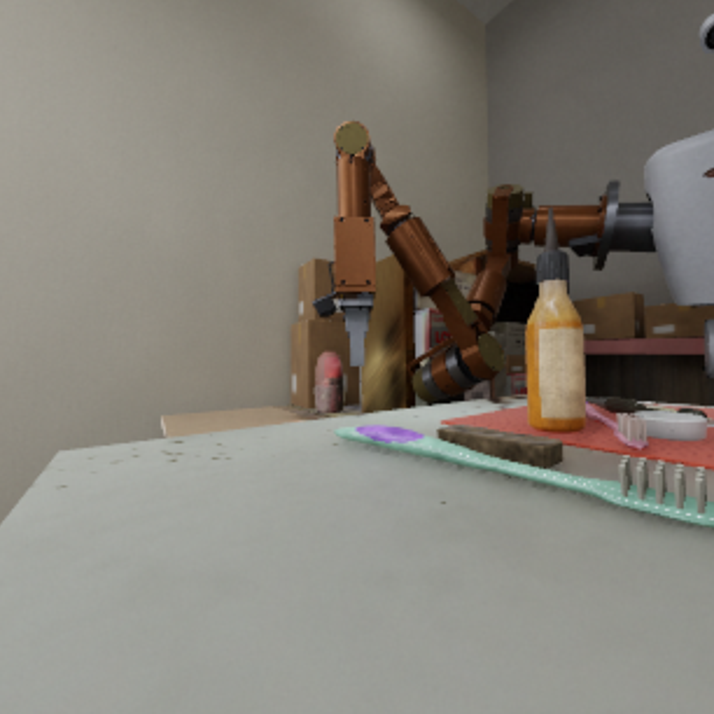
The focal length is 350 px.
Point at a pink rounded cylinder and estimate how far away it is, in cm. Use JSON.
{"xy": [327, 381], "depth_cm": 83.7}
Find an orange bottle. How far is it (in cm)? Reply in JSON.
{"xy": [556, 402], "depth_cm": 19.5}
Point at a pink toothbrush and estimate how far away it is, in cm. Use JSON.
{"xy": [626, 430], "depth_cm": 16.4}
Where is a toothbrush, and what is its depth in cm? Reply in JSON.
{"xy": [628, 498], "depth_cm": 10.1}
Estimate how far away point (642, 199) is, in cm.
114.9
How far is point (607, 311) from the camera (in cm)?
112.3
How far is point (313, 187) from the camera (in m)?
1.102
